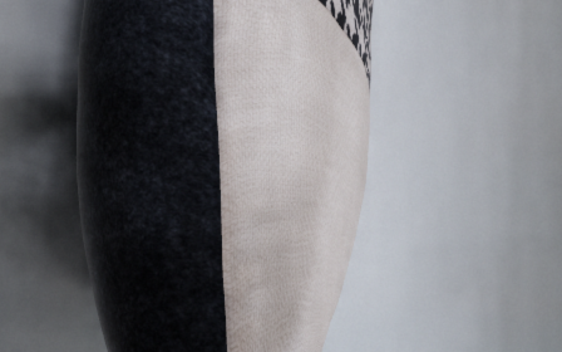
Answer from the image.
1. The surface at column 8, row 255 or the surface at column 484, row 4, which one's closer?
Closer: the surface at column 8, row 255
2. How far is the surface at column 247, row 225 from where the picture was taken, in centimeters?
It's 17.1 cm away.
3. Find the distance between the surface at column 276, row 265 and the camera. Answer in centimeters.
17.9 cm, roughly.
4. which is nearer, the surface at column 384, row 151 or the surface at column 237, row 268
I'd say the surface at column 237, row 268.
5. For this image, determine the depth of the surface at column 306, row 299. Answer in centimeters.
I'd estimate 19.5 cm.
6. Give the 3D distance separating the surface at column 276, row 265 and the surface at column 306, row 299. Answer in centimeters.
Around 2.3 cm.
